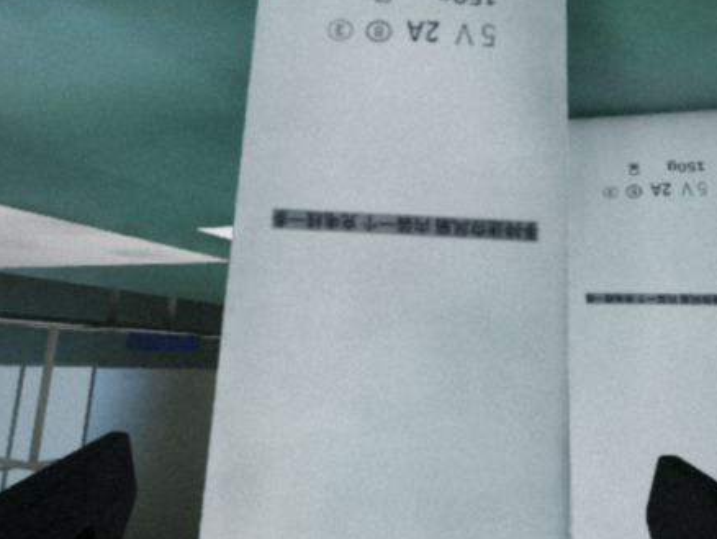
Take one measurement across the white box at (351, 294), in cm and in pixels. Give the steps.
Physical size ≈ 6.8 cm
Edges: (226, 294), (567, 294)
Apparent size = 567 - 226 = 341 px
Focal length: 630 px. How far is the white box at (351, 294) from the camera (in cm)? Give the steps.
Distance = focal length · physical size / apparent size = 630 · 6.8 / 341 = 12.6 cm
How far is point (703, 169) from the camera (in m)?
0.246
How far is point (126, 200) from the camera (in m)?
0.461
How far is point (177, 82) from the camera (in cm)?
25.2
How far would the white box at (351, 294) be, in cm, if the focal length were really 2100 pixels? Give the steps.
Distance = focal length · physical size / apparent size = 2100 · 6.8 / 341 = 41.9 cm
